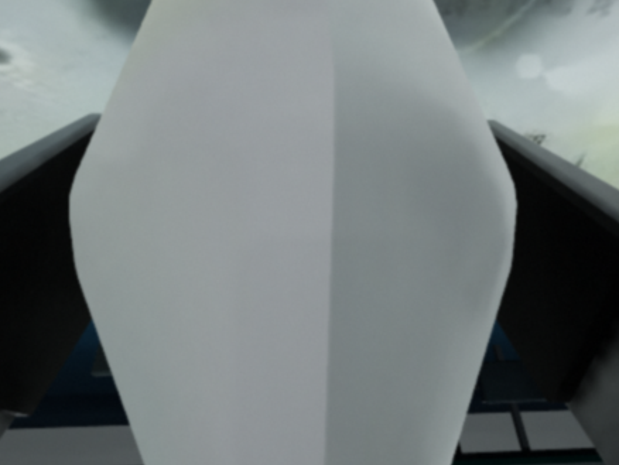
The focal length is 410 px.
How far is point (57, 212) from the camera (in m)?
0.063
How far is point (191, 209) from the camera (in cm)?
4.2
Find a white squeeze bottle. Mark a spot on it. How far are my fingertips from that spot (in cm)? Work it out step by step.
Where the fingertips would meet: pixel (298, 181), depth ≈ 9.5 cm
White squeeze bottle: pixel (296, 134), depth ≈ 4.2 cm
Forward = object depth - fingertip depth = 4.2 - 9.5 = -5.3 cm
Right of the fingertips ≈ 0.3 cm
Down from the fingertips ≈ 0.3 cm
Total distance = √(forward² + right² + down²) = √((-5.3)² + 0.3² + 0.3²) = 5.3 cm
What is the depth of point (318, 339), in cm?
4.0
